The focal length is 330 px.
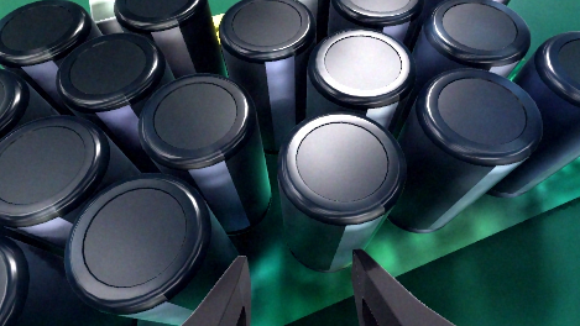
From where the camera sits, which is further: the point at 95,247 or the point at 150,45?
the point at 150,45

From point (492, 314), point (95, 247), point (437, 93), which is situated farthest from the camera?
point (492, 314)

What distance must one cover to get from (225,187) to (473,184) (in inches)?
2.97

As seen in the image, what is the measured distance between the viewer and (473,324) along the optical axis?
12.7 centimetres

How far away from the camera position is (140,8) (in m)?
0.122

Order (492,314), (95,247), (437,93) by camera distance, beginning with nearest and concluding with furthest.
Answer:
1. (95,247)
2. (437,93)
3. (492,314)

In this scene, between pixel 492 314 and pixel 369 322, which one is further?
pixel 492 314

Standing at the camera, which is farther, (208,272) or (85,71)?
(85,71)

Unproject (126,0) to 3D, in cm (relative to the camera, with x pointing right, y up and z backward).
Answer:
(-6.2, 6.2, -12.4)

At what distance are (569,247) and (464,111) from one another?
0.322 feet

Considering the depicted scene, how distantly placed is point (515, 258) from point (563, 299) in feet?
0.070

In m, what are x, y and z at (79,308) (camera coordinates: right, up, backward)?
(-0.060, -0.042, -0.093)

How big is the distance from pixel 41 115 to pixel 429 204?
136mm

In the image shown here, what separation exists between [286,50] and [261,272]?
0.088 m

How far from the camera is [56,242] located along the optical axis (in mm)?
94

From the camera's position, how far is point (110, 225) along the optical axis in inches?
3.16

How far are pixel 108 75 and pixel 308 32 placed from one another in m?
0.067

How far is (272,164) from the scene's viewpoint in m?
0.161

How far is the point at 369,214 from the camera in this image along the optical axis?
8.0cm

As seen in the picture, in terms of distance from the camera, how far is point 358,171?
0.086 meters

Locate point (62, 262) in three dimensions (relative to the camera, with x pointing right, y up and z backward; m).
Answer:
(-0.066, -0.029, -0.095)

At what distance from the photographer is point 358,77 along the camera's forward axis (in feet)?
0.335

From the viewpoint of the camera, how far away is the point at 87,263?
0.076m
